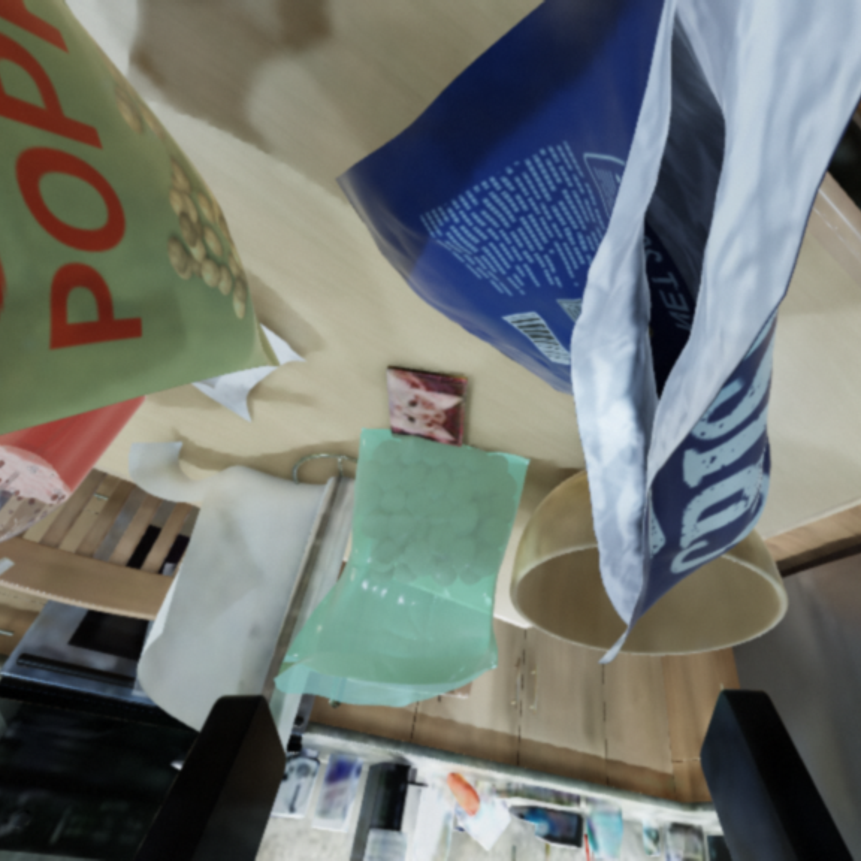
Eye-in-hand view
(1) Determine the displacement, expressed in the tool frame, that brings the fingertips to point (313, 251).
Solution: 140 millimeters to the left; 21 millimeters up; 339 millimeters forward
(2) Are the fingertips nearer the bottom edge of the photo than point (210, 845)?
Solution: no
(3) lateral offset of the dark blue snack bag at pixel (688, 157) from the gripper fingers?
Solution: 63 millimeters to the right
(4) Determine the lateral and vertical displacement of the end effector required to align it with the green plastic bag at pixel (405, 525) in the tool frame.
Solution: 86 millimeters to the left; 220 millimeters down
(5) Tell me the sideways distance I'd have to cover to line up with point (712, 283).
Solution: 38 millimeters to the right
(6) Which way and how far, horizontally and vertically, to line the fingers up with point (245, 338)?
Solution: 109 millimeters to the left; 16 millimeters up
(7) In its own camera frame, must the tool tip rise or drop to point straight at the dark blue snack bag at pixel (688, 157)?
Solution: up
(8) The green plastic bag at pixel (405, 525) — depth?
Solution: 473 millimeters
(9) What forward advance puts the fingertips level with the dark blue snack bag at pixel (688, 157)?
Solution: 128 millimeters
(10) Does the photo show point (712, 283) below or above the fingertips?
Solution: above
